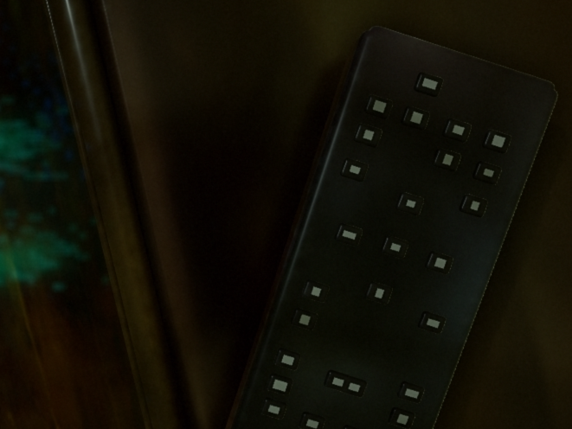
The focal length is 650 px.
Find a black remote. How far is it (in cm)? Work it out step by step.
Location: (369, 335)
Opposite edges: (265, 308), (454, 371)
Span in the image = √((454 − 265)² + (371 − 308)²) = 199 px
Physical span ≈ 5.2 cm
Distance from the camera = focal length × physical span / span in the image = 650 × 5.2 / 199 = 17.0 cm
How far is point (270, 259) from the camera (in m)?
0.192
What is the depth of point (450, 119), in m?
0.159
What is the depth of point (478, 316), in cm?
19.4
